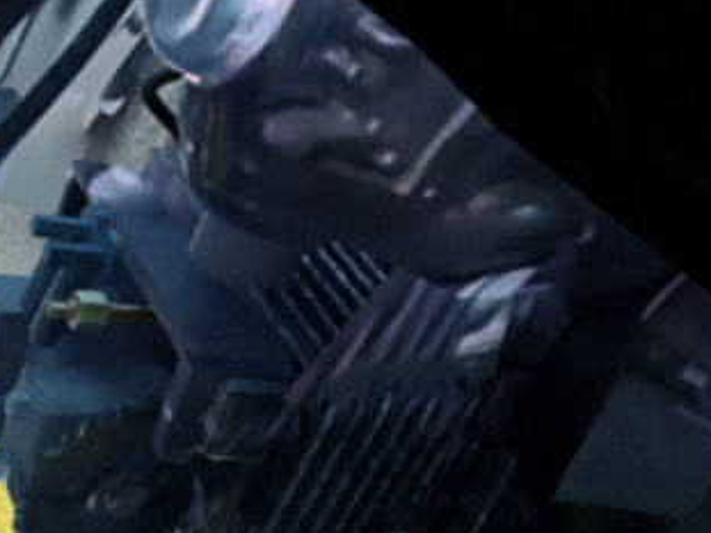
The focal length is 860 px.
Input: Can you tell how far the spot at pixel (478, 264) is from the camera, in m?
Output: 0.281 m, roughly.
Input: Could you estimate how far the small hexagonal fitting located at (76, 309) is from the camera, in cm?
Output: 26.3 cm.
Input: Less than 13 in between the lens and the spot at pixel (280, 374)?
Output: yes
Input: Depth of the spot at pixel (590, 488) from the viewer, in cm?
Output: Depth: 26.7 cm.
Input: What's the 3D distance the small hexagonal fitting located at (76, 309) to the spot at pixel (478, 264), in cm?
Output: Estimated: 13.0 cm.
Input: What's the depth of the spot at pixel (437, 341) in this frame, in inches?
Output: That's 11.2 in.
